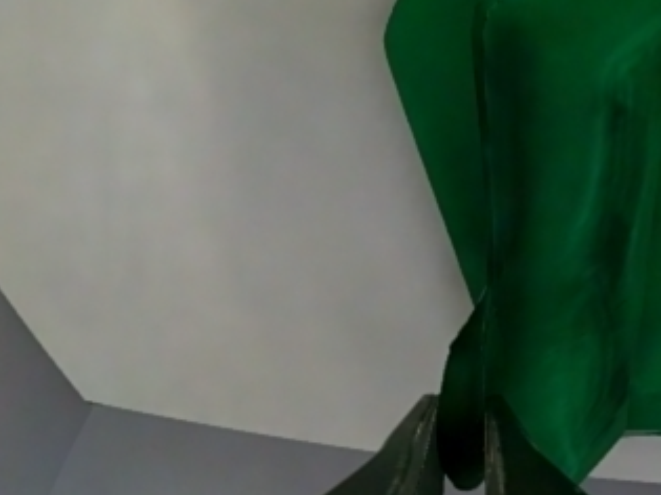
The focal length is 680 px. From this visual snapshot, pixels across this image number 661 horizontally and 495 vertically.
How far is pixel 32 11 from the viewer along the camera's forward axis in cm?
17.5

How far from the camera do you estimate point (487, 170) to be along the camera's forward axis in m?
0.102

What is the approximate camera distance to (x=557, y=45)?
0.304 feet

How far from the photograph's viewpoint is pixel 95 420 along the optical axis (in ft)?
1.299

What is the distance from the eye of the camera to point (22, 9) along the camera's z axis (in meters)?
0.176

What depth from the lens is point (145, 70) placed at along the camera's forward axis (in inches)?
7.03

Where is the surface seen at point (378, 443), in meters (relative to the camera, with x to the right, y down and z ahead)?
(0.020, 0.085, 0.286)

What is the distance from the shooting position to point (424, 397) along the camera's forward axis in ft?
0.454

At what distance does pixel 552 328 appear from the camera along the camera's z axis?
0.141 meters

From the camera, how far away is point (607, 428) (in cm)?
19.0

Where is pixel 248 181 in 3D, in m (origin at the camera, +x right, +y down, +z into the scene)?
(-0.024, -0.019, 0.196)

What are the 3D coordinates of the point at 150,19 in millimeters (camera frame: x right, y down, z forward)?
(-48, -59, 166)
